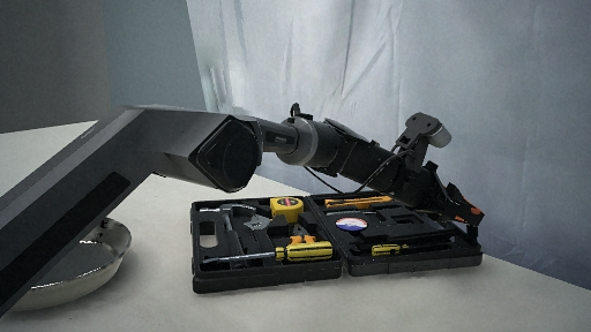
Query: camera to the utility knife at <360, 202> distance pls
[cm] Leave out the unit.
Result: 91.8
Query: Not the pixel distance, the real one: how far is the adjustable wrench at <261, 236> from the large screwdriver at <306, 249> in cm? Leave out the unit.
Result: 10.3
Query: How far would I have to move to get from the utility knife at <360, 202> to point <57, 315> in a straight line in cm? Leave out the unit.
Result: 51.9
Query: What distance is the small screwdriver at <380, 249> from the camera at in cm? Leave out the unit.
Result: 74.9
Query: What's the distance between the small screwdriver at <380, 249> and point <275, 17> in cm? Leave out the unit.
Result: 61.8
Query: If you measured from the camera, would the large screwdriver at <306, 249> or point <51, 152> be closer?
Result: large screwdriver at <306, 249>
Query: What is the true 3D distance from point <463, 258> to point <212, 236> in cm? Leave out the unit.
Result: 38.8
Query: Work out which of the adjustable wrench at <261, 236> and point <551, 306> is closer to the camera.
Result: point <551, 306>
